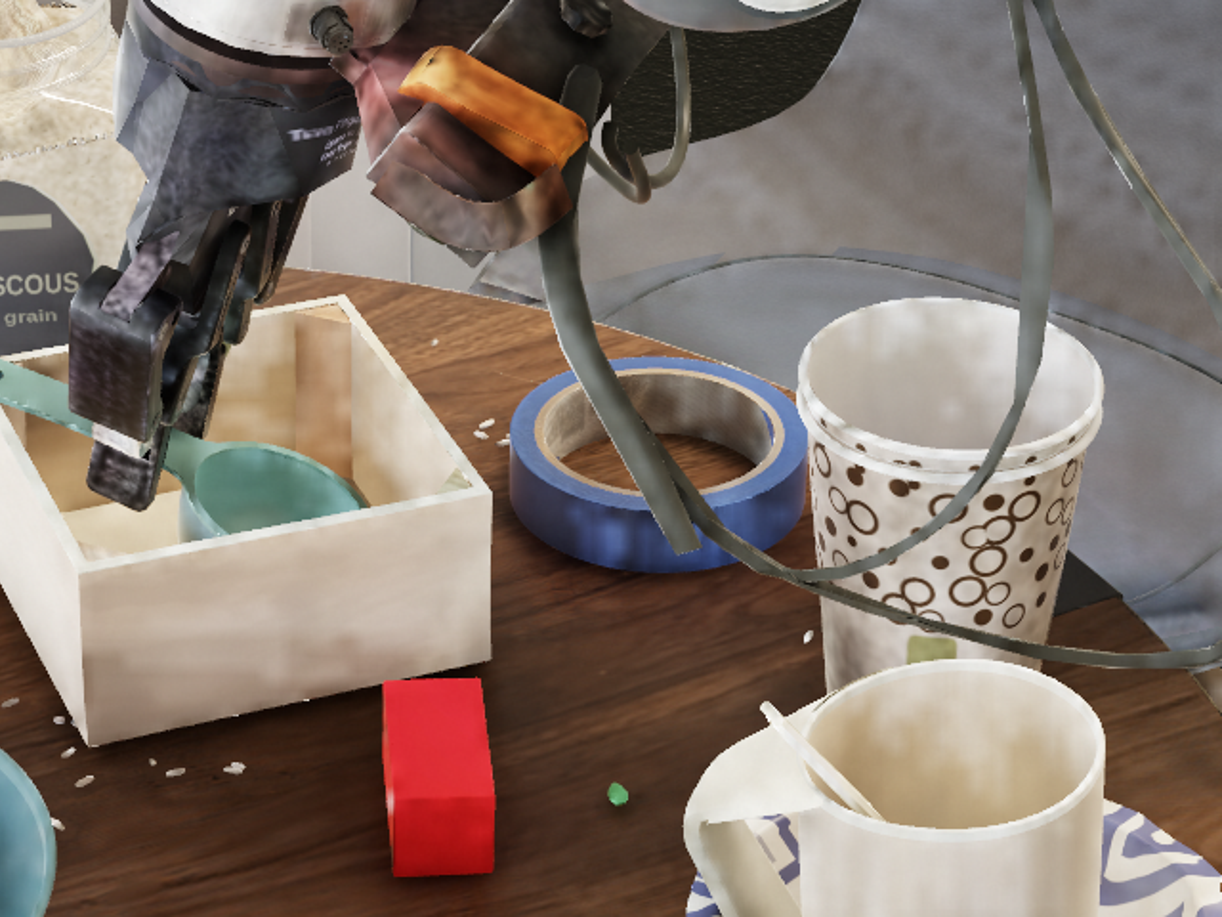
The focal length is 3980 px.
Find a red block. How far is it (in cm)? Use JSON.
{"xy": [428, 791], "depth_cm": 113.3}
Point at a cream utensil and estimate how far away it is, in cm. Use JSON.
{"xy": [839, 780], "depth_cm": 100.4}
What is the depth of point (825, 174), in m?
2.890
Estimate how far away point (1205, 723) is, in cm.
121.2
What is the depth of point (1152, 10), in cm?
277.9
